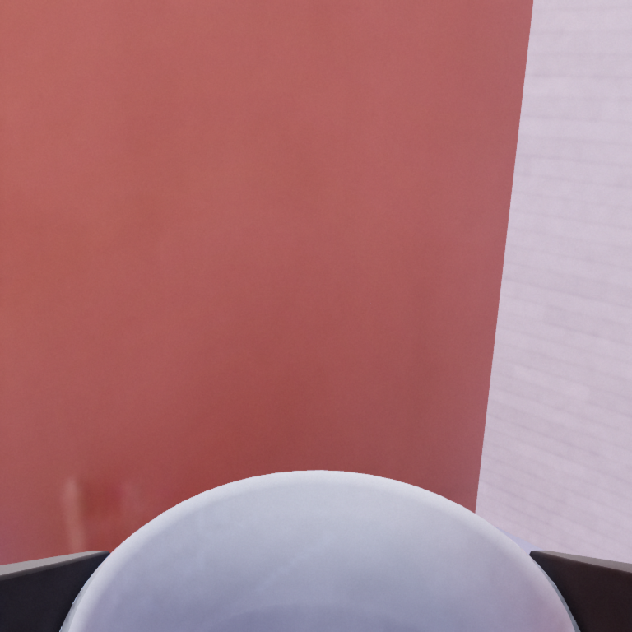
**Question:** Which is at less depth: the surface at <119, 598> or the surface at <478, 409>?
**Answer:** the surface at <119, 598>

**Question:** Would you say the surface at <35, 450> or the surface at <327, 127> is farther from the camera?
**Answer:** the surface at <327, 127>

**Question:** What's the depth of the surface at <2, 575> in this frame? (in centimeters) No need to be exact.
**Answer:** 6 cm

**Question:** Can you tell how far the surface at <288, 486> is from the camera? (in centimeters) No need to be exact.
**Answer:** 10 cm

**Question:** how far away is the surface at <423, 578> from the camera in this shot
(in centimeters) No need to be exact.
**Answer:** 10 cm

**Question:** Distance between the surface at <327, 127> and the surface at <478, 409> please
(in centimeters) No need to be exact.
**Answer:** 83 cm

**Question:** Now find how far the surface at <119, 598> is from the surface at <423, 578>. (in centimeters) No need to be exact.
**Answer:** 4 cm

